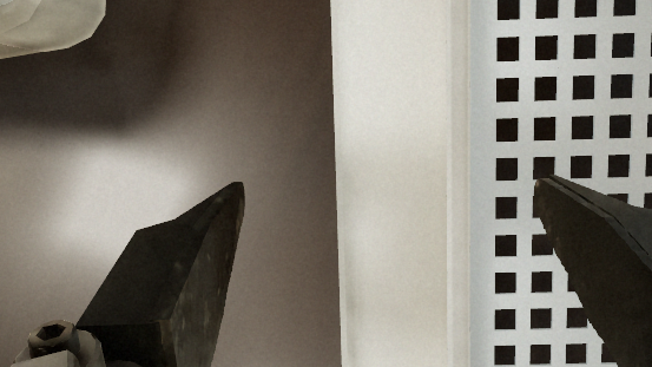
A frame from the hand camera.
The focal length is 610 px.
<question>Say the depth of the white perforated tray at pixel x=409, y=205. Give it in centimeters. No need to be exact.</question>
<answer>12</answer>
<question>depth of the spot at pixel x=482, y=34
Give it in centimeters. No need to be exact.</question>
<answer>16</answer>
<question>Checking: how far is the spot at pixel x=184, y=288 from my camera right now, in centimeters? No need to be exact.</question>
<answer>9</answer>
